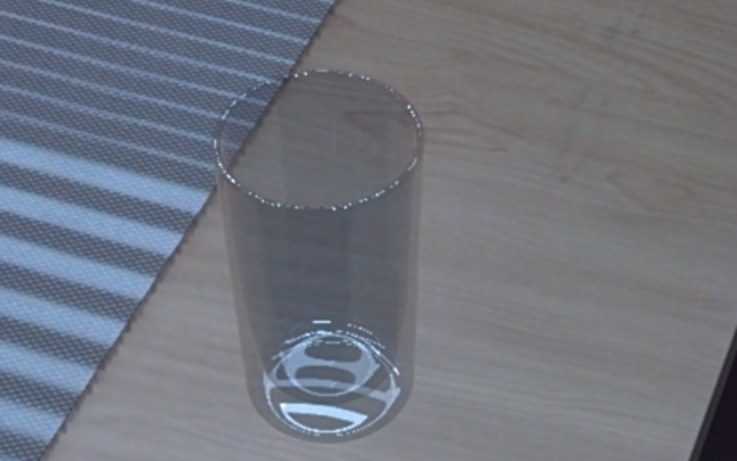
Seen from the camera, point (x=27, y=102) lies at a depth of 36.6 in.
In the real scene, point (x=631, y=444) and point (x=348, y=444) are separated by 3.6 in, point to point.
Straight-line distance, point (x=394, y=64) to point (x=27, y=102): 5.4 in.
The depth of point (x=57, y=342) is 33.2 in.
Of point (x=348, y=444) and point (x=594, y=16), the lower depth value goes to point (x=348, y=444).
